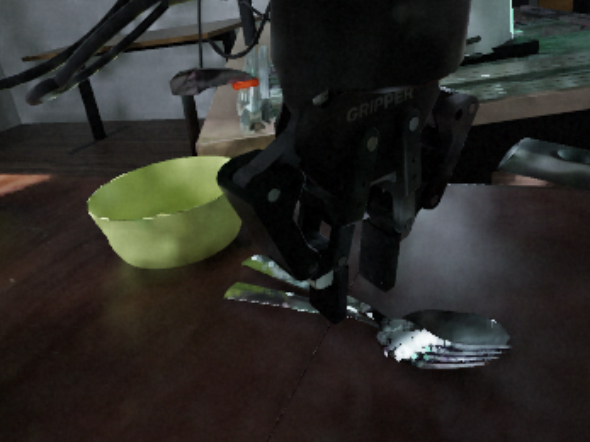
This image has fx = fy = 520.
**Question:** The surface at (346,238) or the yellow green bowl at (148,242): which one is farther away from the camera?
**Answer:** The yellow green bowl at (148,242).

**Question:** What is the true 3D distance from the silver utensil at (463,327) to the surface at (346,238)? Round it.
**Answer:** 8 centimetres.

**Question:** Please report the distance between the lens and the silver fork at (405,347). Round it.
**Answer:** 25 centimetres.

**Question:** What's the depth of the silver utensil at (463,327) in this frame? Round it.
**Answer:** 26 centimetres.

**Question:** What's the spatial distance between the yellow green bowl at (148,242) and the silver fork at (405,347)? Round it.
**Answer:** 18 centimetres.

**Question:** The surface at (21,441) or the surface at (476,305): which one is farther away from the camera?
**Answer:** The surface at (476,305).

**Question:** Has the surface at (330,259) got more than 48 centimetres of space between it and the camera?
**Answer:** Nope.

